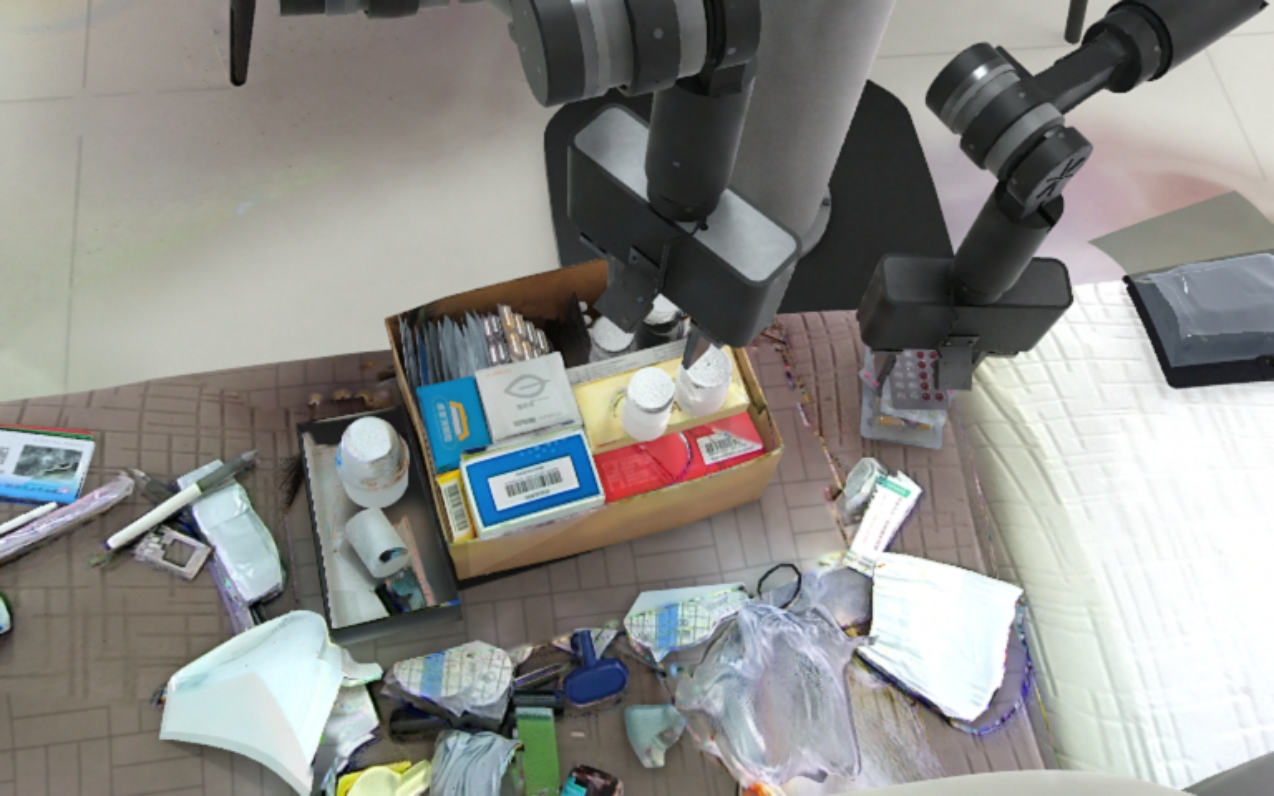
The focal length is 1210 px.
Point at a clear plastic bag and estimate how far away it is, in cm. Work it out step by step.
Location: (787, 689)
Opposite edges: (761, 781), (784, 608)
Size in pixels = √((784 − 761)² + (781 − 608)²) = 175 px
Physical size ≈ 12.9 cm
Distance = focal length × physical size ÷ size in pixels = 1210 × 12.9 ÷ 175 = 89.2 cm
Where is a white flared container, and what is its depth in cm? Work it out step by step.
Location: (226, 698)
Opposite edges: (230, 751), (315, 613)
Size in pixels = √((315 − 230)² + (751 − 613)²) = 162 px
Physical size ≈ 11.2 cm
Distance = focal length × physical size ÷ size in pixels = 1210 × 11.2 ÷ 162 = 83.7 cm
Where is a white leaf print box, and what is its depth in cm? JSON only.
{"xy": [538, 387], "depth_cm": 94.7}
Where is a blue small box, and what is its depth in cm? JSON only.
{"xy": [450, 423], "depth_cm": 93.3}
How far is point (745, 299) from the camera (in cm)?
67.3
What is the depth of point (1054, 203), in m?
0.821
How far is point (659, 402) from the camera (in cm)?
88.4
